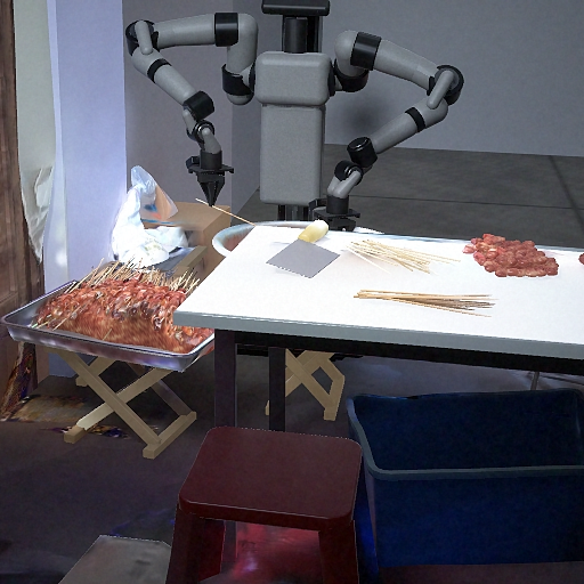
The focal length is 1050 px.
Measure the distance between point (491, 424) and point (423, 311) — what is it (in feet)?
1.752

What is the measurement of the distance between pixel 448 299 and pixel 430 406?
1.484ft

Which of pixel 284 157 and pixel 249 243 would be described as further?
pixel 284 157

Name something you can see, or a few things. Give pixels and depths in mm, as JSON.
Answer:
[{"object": "metal tray", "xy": [120, 351], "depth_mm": 2241}, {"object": "red plastic stool", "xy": [228, 492], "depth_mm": 1597}]

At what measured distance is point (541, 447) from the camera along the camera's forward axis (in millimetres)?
2272

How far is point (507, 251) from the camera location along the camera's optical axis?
6.849ft

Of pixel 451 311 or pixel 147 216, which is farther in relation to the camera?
pixel 147 216

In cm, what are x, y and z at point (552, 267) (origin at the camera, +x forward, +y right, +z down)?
(204.6, 50.6, -4.8)

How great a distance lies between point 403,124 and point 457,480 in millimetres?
1035

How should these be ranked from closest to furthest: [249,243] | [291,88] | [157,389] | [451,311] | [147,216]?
[451,311] < [249,243] < [157,389] < [291,88] < [147,216]

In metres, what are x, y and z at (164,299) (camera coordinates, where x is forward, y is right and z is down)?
(2.339, -0.283, 0.016)

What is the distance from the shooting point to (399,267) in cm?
206.8

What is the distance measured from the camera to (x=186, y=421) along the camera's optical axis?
2494 millimetres

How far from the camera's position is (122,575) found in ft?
5.945

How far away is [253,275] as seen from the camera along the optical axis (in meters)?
1.994

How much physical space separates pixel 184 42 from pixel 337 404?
1.025m

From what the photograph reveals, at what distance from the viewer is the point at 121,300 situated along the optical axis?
2.369 m

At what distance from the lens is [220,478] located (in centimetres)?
163.7
